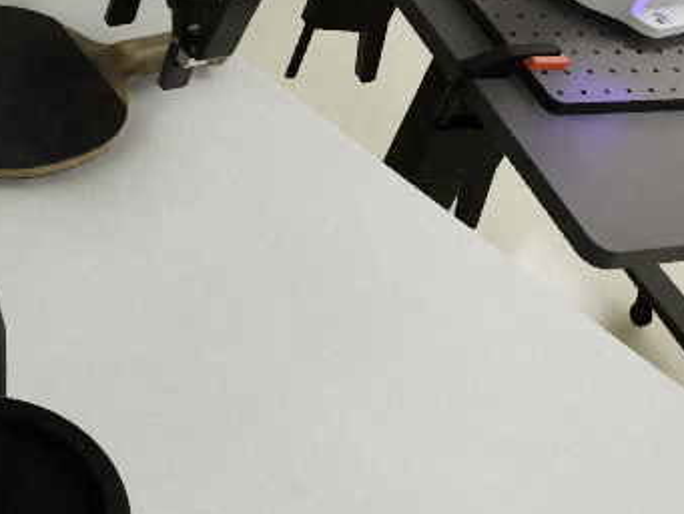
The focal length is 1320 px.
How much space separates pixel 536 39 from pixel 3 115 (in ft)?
1.635

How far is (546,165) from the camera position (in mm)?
1003

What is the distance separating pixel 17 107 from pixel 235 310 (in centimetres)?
18.6

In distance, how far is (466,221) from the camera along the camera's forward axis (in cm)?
119.8

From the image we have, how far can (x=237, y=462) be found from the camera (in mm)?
685

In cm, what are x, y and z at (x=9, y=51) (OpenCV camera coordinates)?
(-21.2, -13.1, 83.1)

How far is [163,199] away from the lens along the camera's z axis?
0.806 m

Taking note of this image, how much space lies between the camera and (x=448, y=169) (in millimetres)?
1125

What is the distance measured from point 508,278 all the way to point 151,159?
9.60 inches

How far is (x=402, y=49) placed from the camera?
2.692 meters

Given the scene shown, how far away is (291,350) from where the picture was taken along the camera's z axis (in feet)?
2.475

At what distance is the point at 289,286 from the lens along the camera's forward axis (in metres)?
0.791

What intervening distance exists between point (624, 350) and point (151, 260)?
311 millimetres

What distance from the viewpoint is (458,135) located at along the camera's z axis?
109.5cm

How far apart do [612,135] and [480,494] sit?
43.2 cm

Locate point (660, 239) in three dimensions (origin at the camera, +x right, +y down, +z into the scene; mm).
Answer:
(236, -13, 985)

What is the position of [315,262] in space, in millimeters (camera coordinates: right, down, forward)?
(-16, 3, 814)
